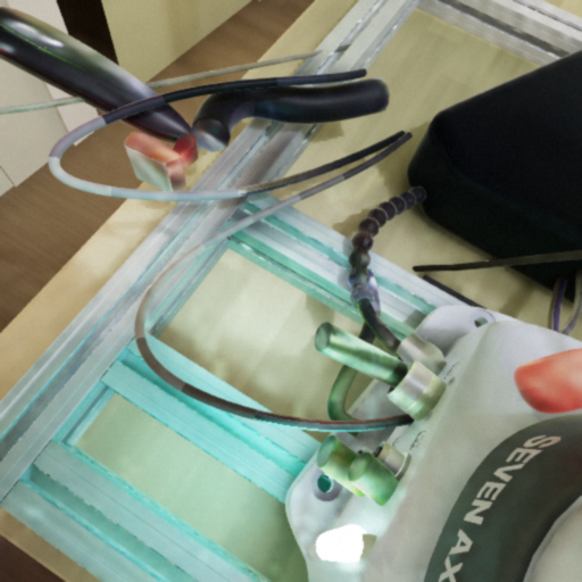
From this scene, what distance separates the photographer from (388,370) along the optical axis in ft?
0.67

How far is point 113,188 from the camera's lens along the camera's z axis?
24.6 centimetres

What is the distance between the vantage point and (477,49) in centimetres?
45.6

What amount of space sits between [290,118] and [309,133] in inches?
2.17

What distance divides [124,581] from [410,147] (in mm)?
375

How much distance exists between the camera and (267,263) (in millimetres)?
314

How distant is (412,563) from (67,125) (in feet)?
4.65

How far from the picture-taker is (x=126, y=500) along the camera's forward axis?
222 mm

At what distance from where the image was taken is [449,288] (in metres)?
0.33

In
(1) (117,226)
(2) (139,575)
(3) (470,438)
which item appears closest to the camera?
(3) (470,438)

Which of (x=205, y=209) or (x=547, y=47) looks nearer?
(x=205, y=209)

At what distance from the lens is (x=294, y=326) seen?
1.015ft

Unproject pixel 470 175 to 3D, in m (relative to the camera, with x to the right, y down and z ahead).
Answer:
(0.123, -0.079, 0.299)

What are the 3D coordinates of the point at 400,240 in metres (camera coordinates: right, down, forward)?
(0.088, -0.041, 0.349)

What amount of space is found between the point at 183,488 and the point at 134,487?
0.092 ft

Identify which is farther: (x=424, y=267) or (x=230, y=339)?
(x=424, y=267)

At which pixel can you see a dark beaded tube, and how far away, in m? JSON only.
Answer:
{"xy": [360, 265], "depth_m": 0.276}

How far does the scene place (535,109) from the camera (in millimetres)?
328
